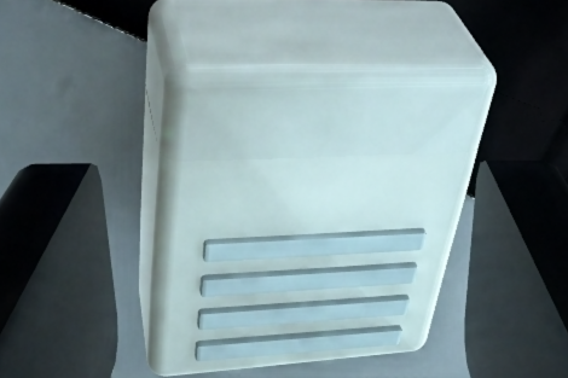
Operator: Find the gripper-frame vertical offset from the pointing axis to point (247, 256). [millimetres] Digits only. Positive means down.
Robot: 15
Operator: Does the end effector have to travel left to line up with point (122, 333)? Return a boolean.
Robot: true
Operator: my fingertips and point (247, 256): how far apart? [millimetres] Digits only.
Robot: 29
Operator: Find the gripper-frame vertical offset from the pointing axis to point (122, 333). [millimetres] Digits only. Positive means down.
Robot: 48
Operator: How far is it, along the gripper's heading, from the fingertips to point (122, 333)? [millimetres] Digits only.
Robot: 57
